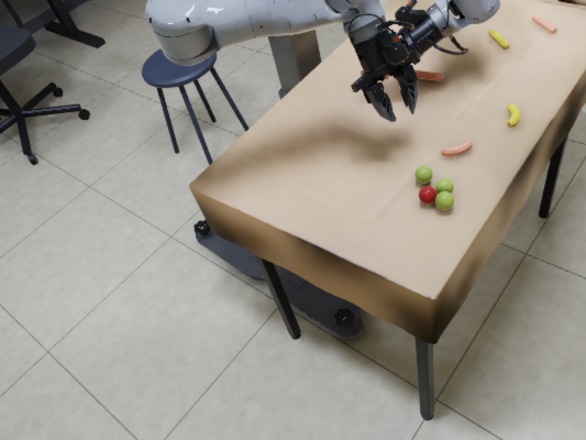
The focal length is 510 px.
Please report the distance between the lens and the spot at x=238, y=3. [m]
Approximately 0.89 metres.
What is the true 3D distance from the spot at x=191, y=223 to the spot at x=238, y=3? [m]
Approximately 1.34 metres.
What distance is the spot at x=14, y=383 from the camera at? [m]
Approximately 1.80 metres.
